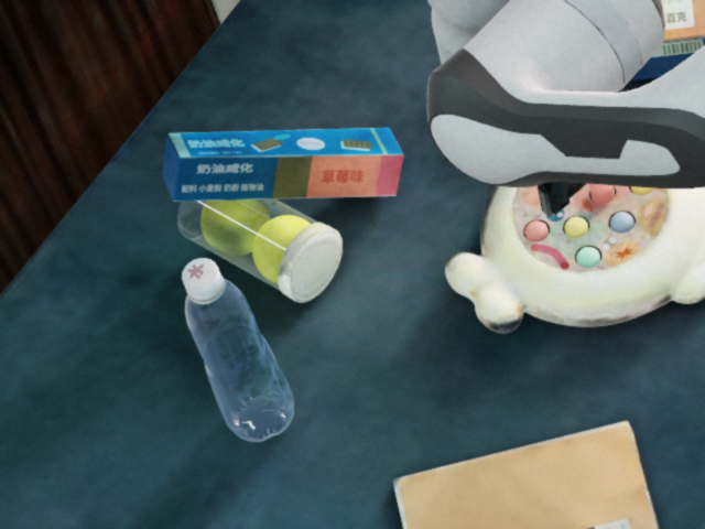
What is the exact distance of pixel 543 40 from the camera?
163.0cm

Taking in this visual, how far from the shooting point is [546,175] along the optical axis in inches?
63.75

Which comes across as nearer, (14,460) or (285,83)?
(14,460)

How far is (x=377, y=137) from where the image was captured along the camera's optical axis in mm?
2304

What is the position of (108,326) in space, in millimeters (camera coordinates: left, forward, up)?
(225, 2307, -57)

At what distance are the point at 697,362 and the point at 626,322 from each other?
76 millimetres

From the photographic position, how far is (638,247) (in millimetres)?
2186

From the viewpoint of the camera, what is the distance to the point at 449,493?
213.5 cm

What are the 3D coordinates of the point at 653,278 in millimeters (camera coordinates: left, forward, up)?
(-262, 2175, -12)

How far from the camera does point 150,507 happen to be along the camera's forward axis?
7.197 feet

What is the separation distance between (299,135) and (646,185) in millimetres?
763

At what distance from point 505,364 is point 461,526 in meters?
0.17

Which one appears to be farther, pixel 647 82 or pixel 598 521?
pixel 647 82

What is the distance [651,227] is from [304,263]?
1.015 feet

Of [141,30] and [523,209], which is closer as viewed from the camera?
[523,209]

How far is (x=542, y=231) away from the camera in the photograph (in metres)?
2.21

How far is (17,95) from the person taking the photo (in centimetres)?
272.1
